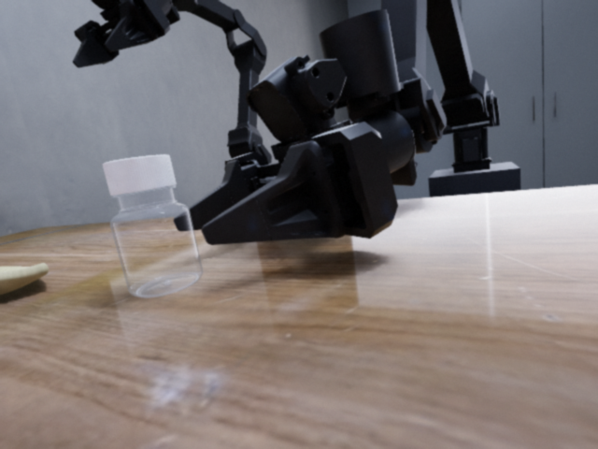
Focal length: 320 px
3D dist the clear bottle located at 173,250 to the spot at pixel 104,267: 14.5 cm
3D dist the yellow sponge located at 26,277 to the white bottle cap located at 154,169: 14.3 cm
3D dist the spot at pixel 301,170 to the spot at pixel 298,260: 6.3 cm
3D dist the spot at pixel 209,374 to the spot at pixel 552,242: 18.7 cm
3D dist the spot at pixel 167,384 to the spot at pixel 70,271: 24.7 cm
